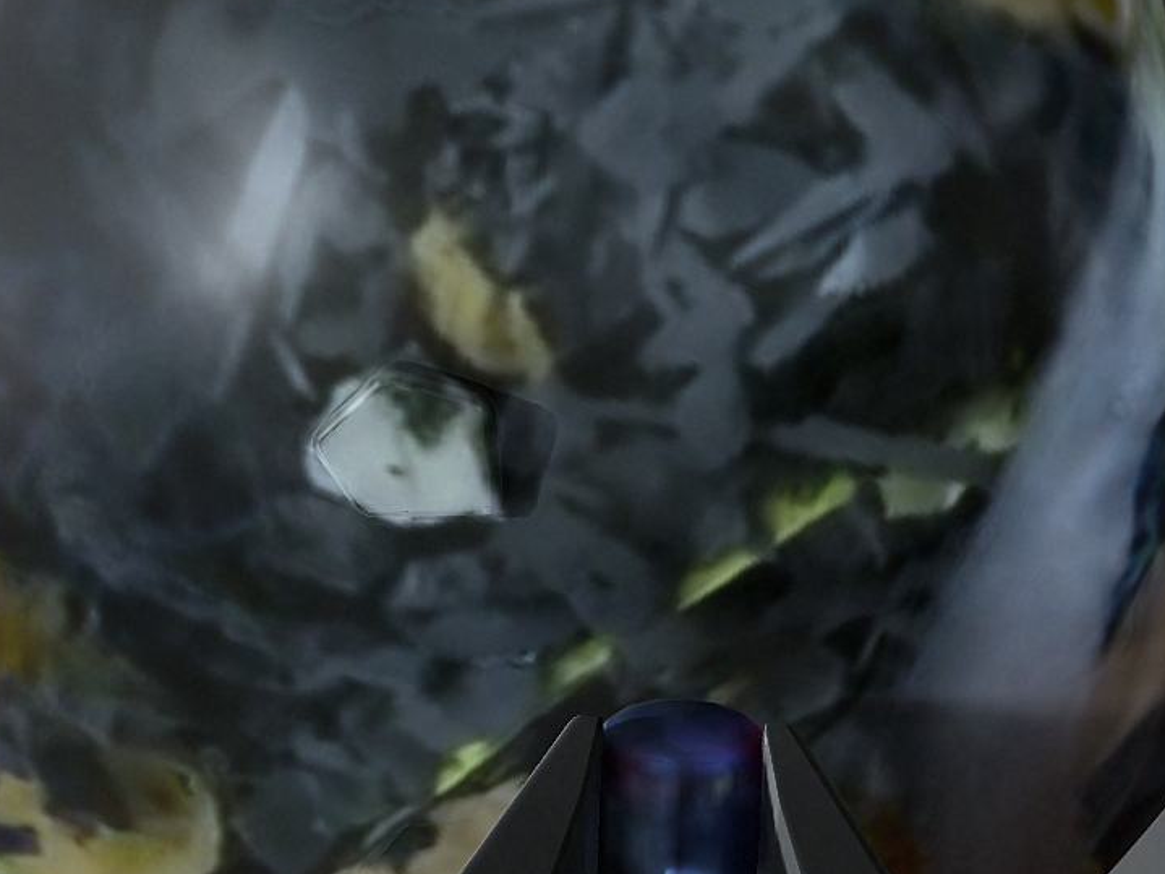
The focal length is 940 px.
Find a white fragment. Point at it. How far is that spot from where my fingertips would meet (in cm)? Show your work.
Where the fingertips would meet: pixel (681, 763), depth ~ 10.2 cm
White fragment: pixel (410, 412), depth ~ 9.7 cm
Ahead = object depth - fingertip depth = 9.7 - 10.2 = -0.5 cm
Right of the fingertips ~ -2.8 cm
Down from the fingertips ~ -3.8 cm
Total distance = sqrt(ahead**2 + right**2 + down**2) = sqrt((-0.5)**2 + (-2.8)**2 + (-3.8)**2) = 4.7 cm
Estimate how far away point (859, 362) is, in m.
0.10
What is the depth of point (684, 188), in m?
0.10
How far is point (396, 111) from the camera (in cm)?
9.8
